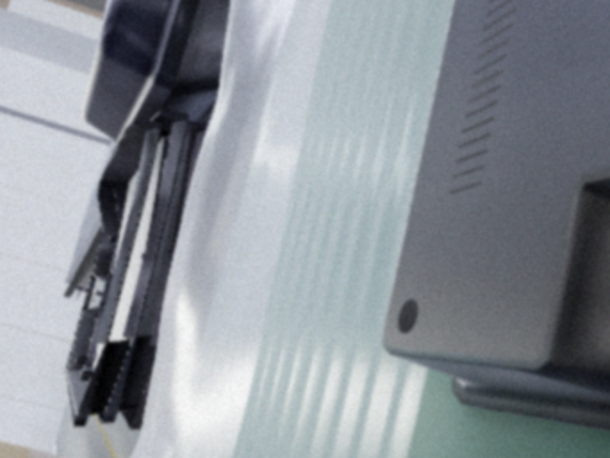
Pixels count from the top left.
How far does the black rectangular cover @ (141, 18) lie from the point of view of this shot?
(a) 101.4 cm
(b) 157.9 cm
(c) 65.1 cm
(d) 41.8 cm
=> c
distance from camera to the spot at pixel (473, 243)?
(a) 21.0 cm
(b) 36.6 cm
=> a
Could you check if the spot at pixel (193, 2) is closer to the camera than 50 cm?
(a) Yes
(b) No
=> b
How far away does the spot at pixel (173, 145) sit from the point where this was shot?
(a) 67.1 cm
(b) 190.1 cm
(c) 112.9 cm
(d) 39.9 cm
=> a
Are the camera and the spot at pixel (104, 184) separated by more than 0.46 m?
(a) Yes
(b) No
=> a
